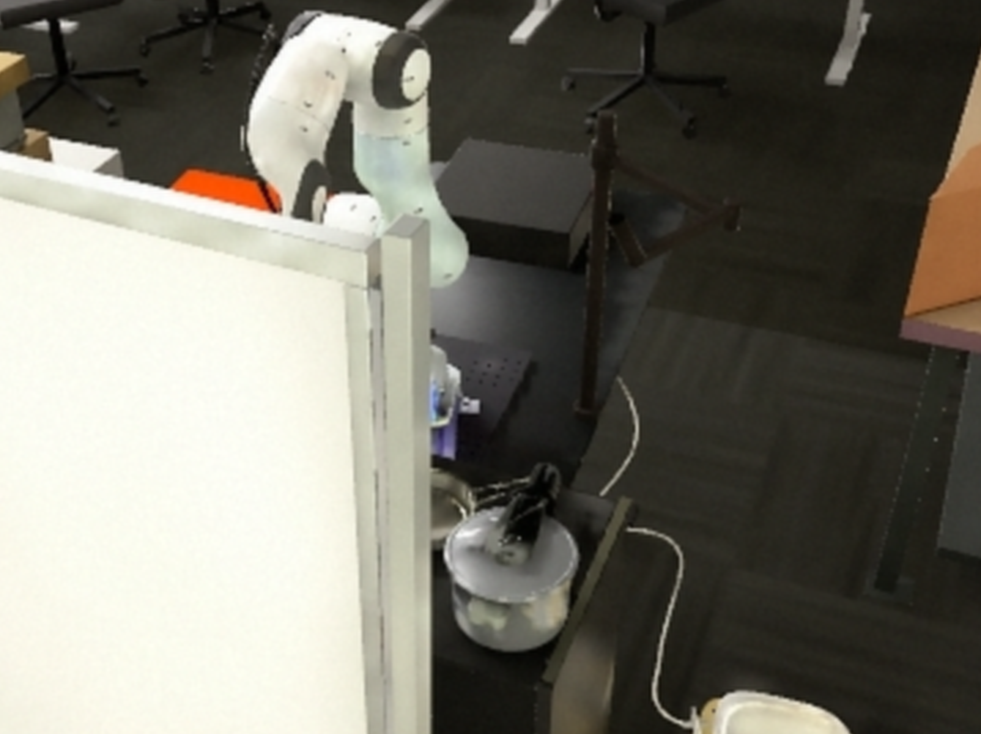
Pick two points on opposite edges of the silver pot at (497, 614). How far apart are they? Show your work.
Actual span ≈ 10.8 cm
Edge pixels: (455, 613), (564, 618)
Span in pixels = √((564 − 455)² + (618 − 613)²) = 109 px
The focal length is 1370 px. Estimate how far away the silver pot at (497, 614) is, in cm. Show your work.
Distance from the camera = focal length × actual span / span in pixels = 1370 × 10.8 / 109 = 135.7 cm
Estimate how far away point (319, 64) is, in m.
1.76
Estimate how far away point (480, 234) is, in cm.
279.5
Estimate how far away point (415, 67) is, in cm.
181.4
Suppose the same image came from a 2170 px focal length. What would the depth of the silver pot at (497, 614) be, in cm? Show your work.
Distance from the camera = focal length × actual span / span in pixels = 2170 × 10.8 / 109 = 215.0 cm
